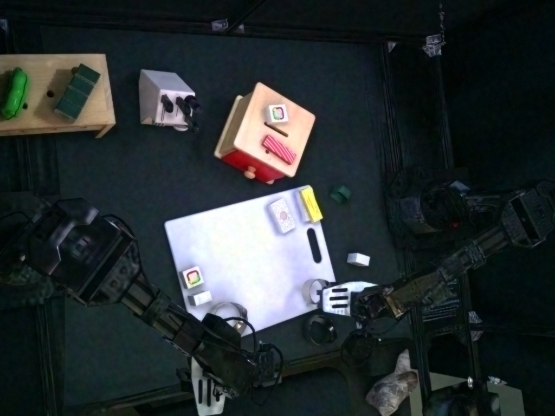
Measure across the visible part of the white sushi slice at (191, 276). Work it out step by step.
Actual size ≈ 4.1 cm
Endpoints: (181, 281), (201, 273)
Apparent size = √((201 - 181)² + (281 - 273)²) = 22 px
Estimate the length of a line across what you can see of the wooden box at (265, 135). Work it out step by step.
Actual size ≈ 18.5 cm
Endpoints: (248, 178), (281, 95)
Apparent size = √((281 - 248)² + (178 - 95)²) = 89 px
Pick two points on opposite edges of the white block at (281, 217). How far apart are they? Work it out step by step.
Actual size ≈ 7.2 cm
Endpoints: (274, 201), (288, 231)
Apparent size = √((288 - 274)² + (231 - 201)²) = 33 px
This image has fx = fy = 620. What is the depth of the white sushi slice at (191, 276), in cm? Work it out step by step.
Distance = focal length · actual size / apparent size = 620 · 4.1 / 22 = 115.5 cm
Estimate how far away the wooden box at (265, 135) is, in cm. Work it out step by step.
Distance = focal length · actual size / apparent size = 620 · 18.5 / 89 = 128.9 cm
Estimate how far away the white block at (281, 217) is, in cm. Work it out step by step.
Distance = focal length · actual size / apparent size = 620 · 7.2 / 33 = 135.3 cm
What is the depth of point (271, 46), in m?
1.420
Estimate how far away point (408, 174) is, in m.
1.530
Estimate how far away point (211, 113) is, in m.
1.331
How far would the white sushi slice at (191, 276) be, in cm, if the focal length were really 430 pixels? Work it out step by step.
Distance = focal length · actual size / apparent size = 430 · 4.1 / 22 = 80.1 cm
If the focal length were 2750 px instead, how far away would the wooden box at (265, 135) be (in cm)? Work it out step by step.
Distance = focal length · actual size / apparent size = 2750 · 18.5 / 89 = 571.6 cm
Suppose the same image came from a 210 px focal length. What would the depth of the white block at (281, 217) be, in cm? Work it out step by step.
Distance = focal length · actual size / apparent size = 210 · 7.2 / 33 = 45.8 cm
